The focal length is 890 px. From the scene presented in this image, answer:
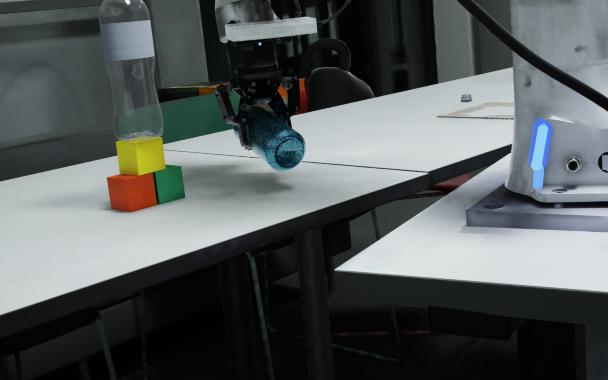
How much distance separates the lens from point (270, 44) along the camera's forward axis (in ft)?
4.485

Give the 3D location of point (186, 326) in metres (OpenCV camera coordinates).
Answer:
(-0.387, 0.450, 2.929)

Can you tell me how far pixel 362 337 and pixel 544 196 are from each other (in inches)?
69.86

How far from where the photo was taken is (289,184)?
1.376m

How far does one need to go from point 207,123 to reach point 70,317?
3.128ft

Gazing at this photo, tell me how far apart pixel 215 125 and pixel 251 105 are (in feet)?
3.948

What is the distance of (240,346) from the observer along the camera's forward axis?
62.89 inches

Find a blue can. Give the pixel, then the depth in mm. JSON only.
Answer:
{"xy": [264, 131], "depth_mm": 1323}

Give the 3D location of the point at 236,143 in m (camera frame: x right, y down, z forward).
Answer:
(-0.140, -0.097, 1.844)

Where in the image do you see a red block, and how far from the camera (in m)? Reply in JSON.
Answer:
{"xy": [132, 196], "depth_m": 1.285}

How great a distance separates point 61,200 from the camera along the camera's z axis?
142.8 cm

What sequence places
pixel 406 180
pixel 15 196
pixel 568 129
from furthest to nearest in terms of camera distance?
pixel 15 196
pixel 406 180
pixel 568 129

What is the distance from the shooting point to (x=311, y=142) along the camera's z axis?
176.3 centimetres

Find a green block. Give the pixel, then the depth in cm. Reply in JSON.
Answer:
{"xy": [166, 186], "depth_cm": 132.4}

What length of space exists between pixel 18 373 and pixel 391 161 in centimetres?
116.6

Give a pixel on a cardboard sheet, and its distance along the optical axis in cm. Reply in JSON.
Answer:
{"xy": [497, 113], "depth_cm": 187.7}

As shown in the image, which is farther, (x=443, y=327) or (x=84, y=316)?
(x=84, y=316)

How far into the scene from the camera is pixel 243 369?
1.607 m

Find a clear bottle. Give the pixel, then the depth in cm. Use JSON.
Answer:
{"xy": [137, 120], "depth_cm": 127.3}

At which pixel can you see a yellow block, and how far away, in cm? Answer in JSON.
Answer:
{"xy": [139, 155], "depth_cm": 128.8}

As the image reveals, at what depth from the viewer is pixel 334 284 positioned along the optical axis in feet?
10.273

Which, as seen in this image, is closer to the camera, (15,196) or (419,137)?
(15,196)

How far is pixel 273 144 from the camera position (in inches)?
50.96
